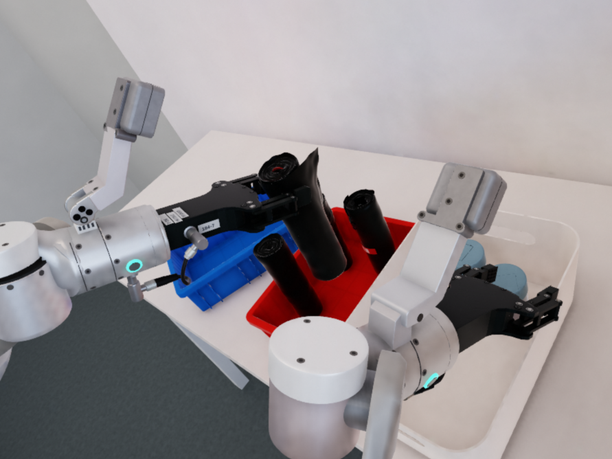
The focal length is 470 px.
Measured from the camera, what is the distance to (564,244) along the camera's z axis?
0.554 metres

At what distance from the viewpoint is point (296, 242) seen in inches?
20.88

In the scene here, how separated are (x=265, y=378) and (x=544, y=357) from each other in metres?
0.375

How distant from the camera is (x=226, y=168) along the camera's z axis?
3.940 ft

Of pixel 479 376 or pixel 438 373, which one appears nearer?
pixel 438 373

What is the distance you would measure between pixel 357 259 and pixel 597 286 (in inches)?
13.52

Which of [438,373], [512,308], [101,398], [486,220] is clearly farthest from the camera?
[101,398]

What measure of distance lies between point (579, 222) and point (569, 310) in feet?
0.496

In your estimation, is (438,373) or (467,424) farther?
(467,424)

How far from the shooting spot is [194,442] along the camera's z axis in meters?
1.553

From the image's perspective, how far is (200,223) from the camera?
43.2 cm

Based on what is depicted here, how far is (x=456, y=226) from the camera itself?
311 mm

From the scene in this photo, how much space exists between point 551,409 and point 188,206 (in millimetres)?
444

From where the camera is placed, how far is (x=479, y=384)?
22.03 inches

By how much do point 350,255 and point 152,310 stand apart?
158.9 cm

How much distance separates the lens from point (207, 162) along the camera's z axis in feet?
4.154

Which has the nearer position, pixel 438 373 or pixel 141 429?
pixel 438 373

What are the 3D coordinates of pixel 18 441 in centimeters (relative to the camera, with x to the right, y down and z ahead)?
(-113.2, 83.3, 187.9)

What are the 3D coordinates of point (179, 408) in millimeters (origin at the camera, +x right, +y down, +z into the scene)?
(-446, 631, 1674)

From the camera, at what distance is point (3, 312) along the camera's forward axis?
0.360m

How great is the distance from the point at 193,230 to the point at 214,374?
4.652 feet

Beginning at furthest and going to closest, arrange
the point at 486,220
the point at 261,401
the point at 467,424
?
the point at 261,401 > the point at 467,424 > the point at 486,220

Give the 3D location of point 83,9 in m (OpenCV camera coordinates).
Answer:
(-0.722, -0.712, 1.510)
